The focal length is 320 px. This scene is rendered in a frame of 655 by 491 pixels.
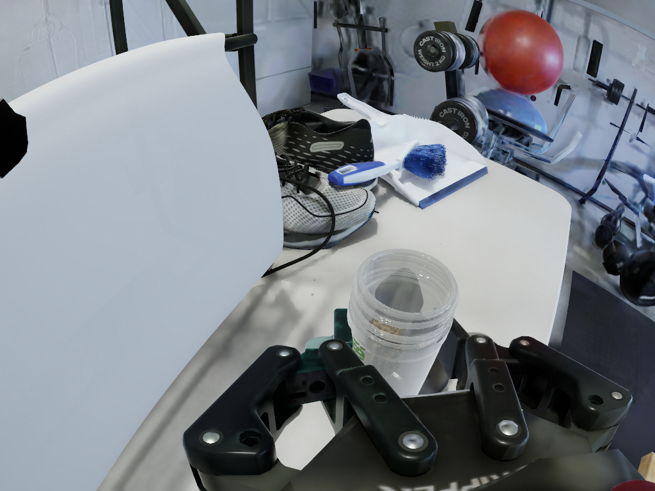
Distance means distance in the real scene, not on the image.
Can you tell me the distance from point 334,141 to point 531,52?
169.5 centimetres

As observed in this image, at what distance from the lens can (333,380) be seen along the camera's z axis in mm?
99

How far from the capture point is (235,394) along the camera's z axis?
85 mm

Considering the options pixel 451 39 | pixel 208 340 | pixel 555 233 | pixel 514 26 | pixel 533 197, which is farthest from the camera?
pixel 514 26

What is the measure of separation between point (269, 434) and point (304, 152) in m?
0.41

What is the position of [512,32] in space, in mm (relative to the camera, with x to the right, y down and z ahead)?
(1032, -1192, 1307)

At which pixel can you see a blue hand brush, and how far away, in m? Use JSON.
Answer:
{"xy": [425, 161], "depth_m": 0.476}

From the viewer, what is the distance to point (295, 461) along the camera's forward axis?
0.21 meters

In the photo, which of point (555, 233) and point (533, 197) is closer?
point (555, 233)

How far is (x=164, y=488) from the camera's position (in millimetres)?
179

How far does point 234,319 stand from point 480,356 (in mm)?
256

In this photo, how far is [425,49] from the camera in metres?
0.78

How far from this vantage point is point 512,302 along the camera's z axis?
332 millimetres

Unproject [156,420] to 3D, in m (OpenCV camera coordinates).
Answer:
(-0.148, 0.152, 0.222)

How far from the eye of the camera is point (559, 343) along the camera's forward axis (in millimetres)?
1221

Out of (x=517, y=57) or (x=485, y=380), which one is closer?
(x=485, y=380)

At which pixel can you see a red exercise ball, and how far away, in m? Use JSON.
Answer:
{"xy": [533, 57], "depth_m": 1.308}

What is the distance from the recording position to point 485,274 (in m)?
0.36

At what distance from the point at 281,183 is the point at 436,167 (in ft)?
0.88
